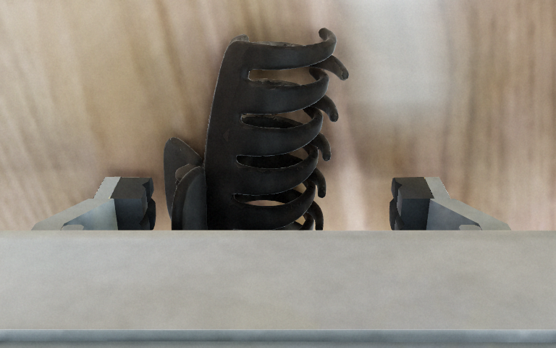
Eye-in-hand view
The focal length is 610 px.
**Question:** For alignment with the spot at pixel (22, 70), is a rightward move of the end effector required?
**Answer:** no

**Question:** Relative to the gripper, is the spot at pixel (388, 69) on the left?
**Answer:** no

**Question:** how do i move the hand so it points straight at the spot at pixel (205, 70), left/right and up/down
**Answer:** 2.2 centimeters left; 3.7 centimeters up

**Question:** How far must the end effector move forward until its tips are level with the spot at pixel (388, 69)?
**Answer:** 1.7 centimeters

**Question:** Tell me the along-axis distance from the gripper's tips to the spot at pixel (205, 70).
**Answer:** 1.6 centimeters

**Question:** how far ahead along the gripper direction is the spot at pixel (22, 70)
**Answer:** 1.4 centimeters

